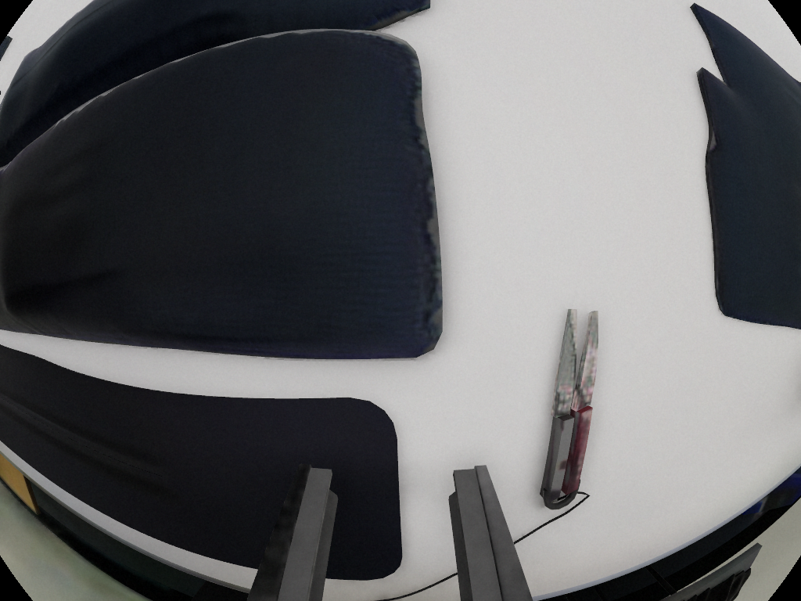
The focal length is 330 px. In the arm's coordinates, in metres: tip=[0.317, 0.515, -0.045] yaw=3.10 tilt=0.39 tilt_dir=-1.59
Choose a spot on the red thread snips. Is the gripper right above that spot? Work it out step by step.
Red thread snips: at (560, 447)
Going straight down, the gripper lands at: (394, 454)
Offset right in the picture ≈ 0.075 m
Offset up in the picture ≈ 0.001 m
Picture right, in the arm's axes = (cos(yaw), sin(yaw)) = (cos(3.10), sin(3.10)) = (-0.999, 0.042)
Picture up, in the arm's axes = (-sin(yaw), cos(yaw)) = (-0.042, -0.999)
Move = offset right × picture right + offset up × picture up = 0.075 × (-0.999, 0.042) + 0.001 × (-0.042, -0.999) = (-0.075, 0.002) m
Target = tip + move = (0.317, 0.515) + (-0.075, 0.002) = (0.242, 0.517) m
Length of the move = √((-0.075)² + 0.002²) = 0.075 m
Lined up (within 0.02 m)? 0.075 ≥ 0.02, so no
